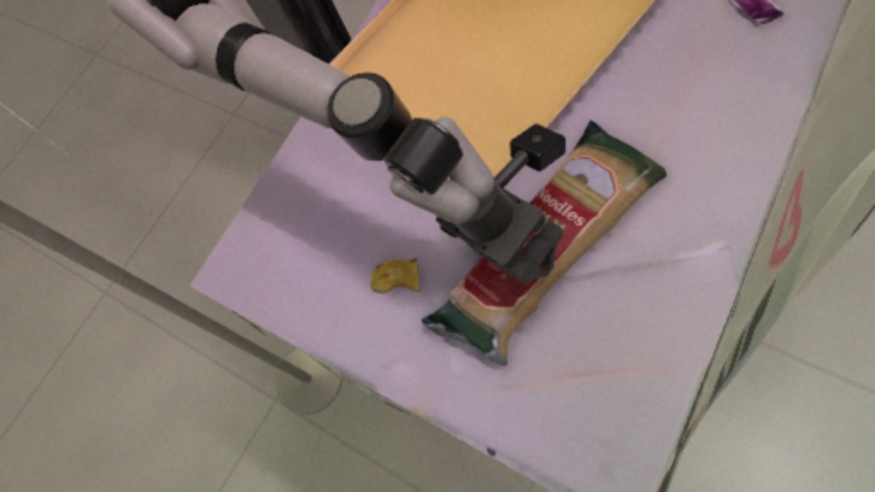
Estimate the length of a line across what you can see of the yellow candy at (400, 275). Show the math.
True size ≈ 5.8 cm
Endpoints: (371, 277), (418, 274)
Apparent size = √((418 − 371)² + (277 − 274)²) = 47 px
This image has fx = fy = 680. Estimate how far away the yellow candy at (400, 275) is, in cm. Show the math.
Distance from the camera = focal length × true size / apparent size = 680 × 5.8 / 47 = 83.9 cm
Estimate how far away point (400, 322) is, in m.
0.784
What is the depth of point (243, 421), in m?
1.571
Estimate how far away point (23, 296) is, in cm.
185.3
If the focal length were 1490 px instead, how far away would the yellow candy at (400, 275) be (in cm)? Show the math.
Distance from the camera = focal length × true size / apparent size = 1490 × 5.8 / 47 = 183.9 cm
